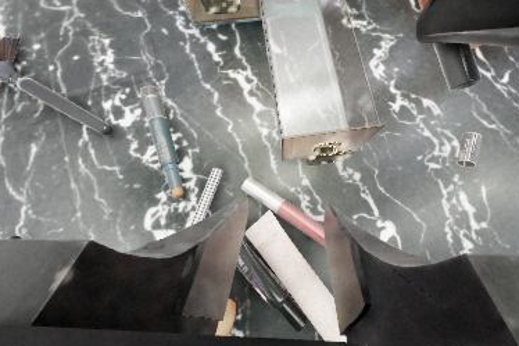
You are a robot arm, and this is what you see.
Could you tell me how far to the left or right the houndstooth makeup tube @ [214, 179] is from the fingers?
Left 71mm
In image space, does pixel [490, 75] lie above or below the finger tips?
Above
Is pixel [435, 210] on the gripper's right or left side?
Right
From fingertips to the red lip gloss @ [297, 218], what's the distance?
Approx. 66mm
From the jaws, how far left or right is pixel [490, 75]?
Right 239mm
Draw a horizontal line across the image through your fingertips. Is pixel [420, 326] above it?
No
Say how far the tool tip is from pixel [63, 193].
Approx. 227mm
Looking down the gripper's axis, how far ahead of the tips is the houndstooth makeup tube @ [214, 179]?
Approx. 50mm
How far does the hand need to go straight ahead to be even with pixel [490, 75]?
Approx. 183mm
